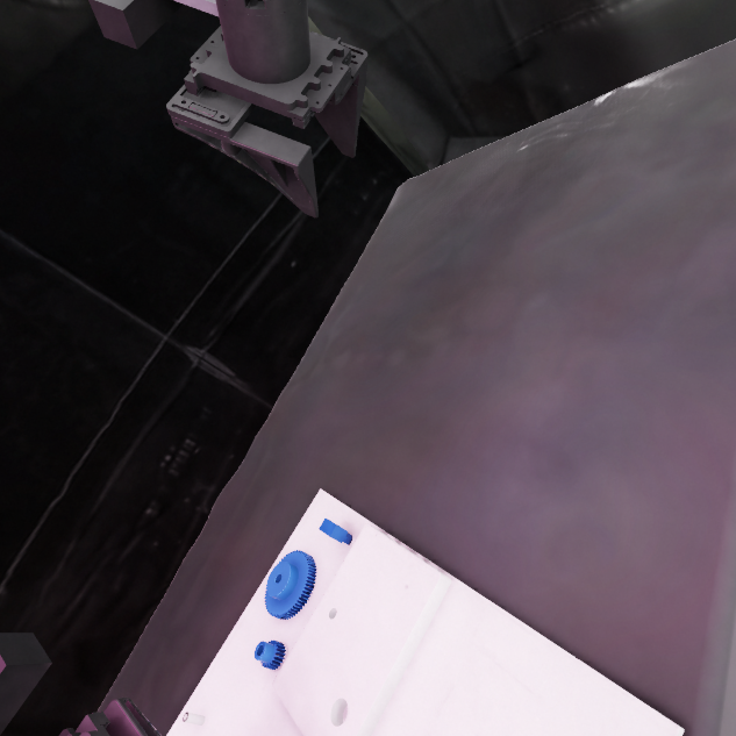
For the large blue gear at <293, 580> and the point at <719, 712>, whose distance to the camera is larger?
large blue gear at <293, 580>
what depth is the point at <529, 159> at
Measure in cm. Number only.
68.2
depth of the point at <474, 405>
Measure in cm. Number only.
48.4
How far from the camera would you say the point at <594, 549> is, in cm? Number only.
32.9
distance camera the point at <264, 661>
Measure in cm. Number only.
45.1
